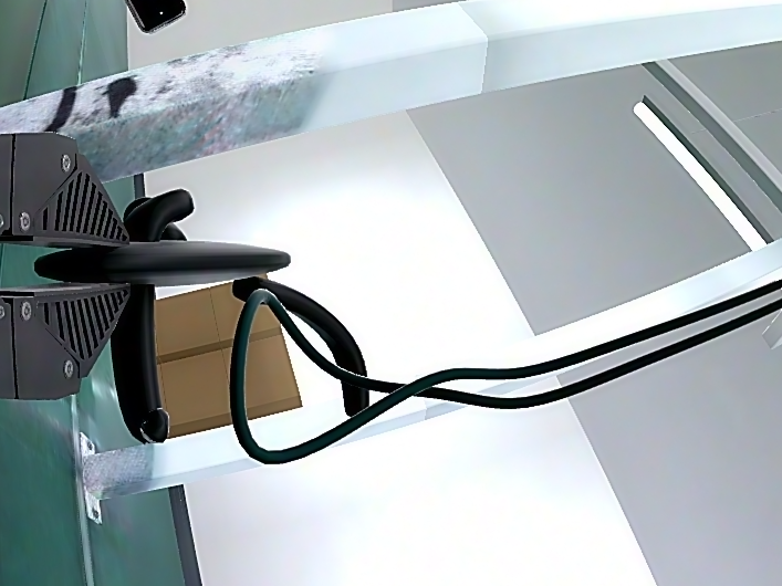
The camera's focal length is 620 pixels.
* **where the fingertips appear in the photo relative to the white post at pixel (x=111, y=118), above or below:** below
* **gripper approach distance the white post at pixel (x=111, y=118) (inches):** 3
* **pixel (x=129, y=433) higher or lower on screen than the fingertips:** lower
